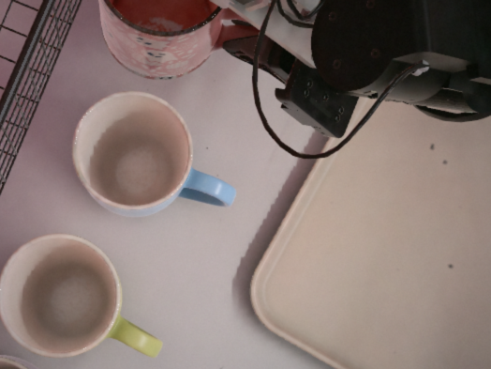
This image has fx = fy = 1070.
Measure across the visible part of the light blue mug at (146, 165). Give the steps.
Actual span ≈ 7.8 cm
Edge pixels: (97, 202), (190, 134)
Span in the image = √((190 − 97)² + (202 − 134)²) = 115 px
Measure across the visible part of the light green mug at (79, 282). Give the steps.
Actual span ≈ 7.8 cm
Edge pixels: (79, 236), (79, 353)
Span in the image = 353 − 236 = 117 px
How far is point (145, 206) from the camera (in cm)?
72.2
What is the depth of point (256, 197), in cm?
83.0
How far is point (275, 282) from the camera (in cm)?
81.9
